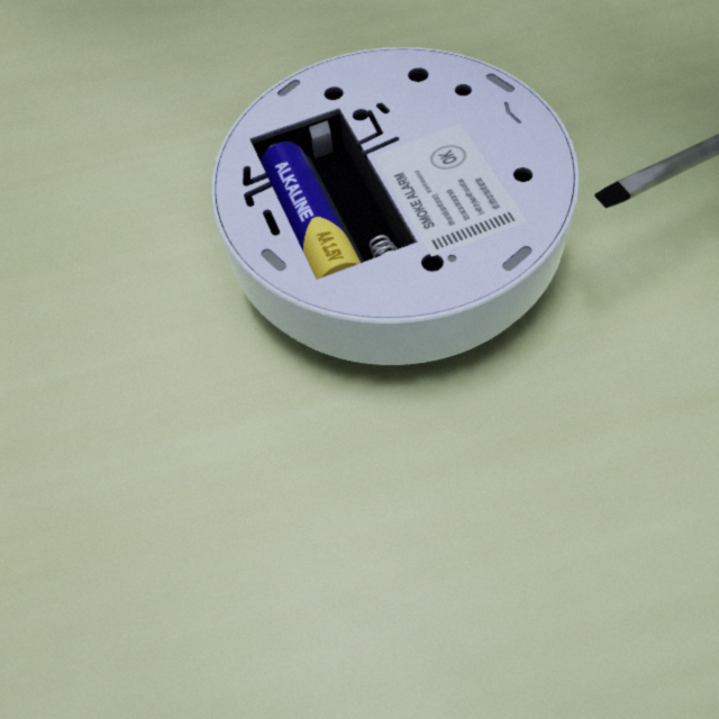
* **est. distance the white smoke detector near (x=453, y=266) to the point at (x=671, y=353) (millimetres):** 73
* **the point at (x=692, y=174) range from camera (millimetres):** 240
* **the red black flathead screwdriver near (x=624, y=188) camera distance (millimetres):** 183
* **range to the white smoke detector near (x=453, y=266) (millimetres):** 185
